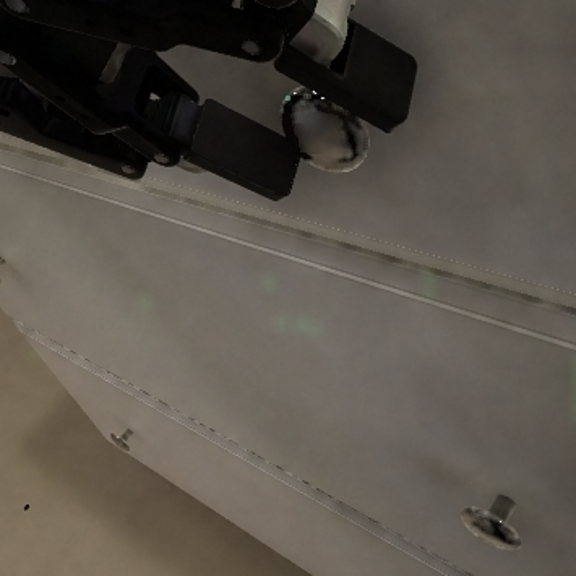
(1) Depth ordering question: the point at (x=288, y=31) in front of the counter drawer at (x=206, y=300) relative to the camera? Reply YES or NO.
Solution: YES
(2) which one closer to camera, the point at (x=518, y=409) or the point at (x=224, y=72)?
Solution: The point at (x=224, y=72) is closer.
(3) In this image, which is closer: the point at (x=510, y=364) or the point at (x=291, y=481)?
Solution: It's the point at (x=510, y=364).
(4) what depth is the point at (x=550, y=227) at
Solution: The depth is 20.9 centimeters.
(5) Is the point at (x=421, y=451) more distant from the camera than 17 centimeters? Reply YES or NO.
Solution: YES
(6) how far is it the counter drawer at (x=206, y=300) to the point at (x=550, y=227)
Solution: Roughly 22.6 centimeters in a straight line.
